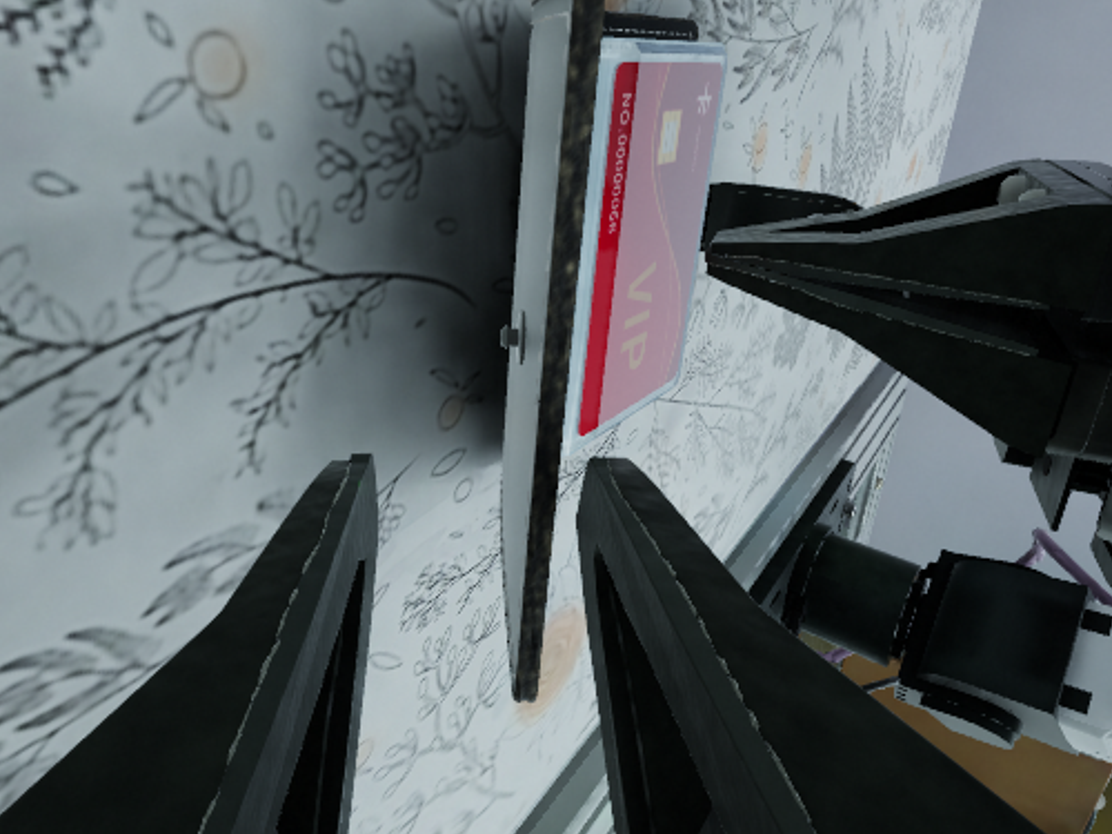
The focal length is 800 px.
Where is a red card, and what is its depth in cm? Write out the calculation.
Position in the image: (599, 336)
Edge pixels: (585, 433), (626, 62)
Apparent span = √((626 − 585)² + (433 − 62)²) = 373 px
Real span ≈ 8.4 cm
Depth = focal length × real span / apparent span = 800 × 8.4 / 373 = 18.0 cm
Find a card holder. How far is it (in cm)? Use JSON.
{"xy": [688, 221], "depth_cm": 20.7}
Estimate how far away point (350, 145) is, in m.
0.133
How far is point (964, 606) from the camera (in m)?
0.419
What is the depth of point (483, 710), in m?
0.227
